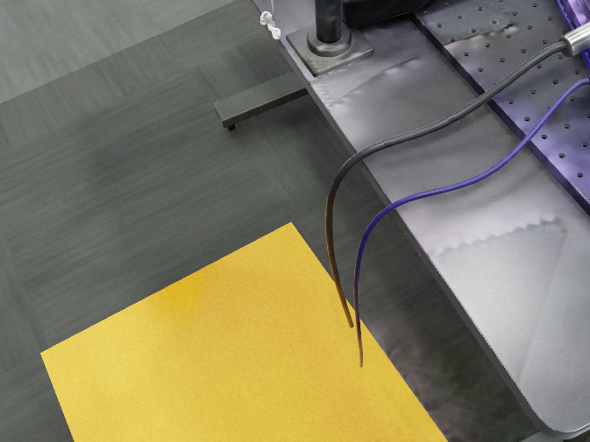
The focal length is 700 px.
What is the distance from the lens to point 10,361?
147.4cm

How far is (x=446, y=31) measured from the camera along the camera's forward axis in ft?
2.401

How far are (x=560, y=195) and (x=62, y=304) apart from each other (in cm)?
120.4

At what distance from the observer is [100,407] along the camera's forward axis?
1.399m

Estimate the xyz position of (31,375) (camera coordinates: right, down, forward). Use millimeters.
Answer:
(-547, 320, 1453)

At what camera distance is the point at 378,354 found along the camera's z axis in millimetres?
1409

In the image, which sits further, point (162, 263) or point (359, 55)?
point (162, 263)

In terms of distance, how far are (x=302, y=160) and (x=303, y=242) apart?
0.239 metres

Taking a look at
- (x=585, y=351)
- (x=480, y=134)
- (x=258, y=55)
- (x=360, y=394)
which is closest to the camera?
(x=585, y=351)

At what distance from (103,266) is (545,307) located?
120.7 centimetres

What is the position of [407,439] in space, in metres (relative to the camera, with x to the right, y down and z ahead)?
(0.210, 0.409, 1.308)

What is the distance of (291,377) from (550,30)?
0.890m

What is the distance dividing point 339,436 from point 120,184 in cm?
81.6

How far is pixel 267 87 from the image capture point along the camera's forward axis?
1.739m

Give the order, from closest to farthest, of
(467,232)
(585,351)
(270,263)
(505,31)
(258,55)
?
1. (585,351)
2. (467,232)
3. (505,31)
4. (270,263)
5. (258,55)

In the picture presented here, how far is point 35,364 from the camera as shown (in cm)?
146.5

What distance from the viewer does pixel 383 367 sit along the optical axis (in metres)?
1.393

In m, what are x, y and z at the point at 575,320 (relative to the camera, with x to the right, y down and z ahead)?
(0.221, 0.079, 0.553)

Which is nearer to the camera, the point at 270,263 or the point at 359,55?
the point at 359,55

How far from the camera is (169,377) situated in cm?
142.1

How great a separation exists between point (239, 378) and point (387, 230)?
18.28 inches

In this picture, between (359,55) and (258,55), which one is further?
(258,55)

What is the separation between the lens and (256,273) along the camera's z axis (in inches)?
60.64
